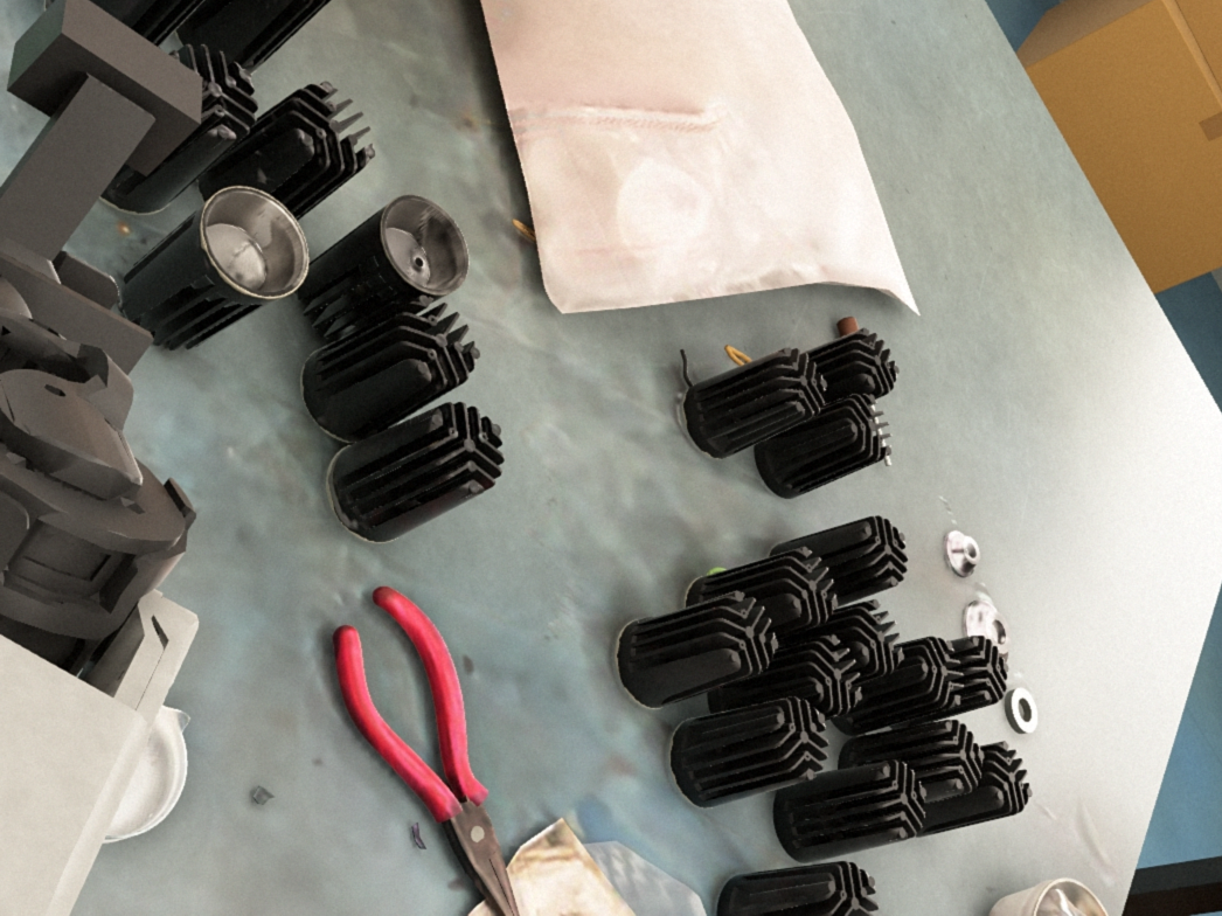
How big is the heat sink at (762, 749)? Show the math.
True size ≈ 8.5 cm
Edge pixels: (670, 769), (823, 736)
Size in pixels = √((823 - 670)² + (769 - 736)²) = 157 px
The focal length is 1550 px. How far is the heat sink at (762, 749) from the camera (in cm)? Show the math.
Depth = focal length × true size / size in pixels = 1550 × 8.5 / 157 = 83.9 cm
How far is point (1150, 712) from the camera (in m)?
1.258
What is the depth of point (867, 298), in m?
1.129
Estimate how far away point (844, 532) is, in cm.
91.6
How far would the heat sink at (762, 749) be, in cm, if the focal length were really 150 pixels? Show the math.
Depth = focal length × true size / size in pixels = 150 × 8.5 / 157 = 8.1 cm
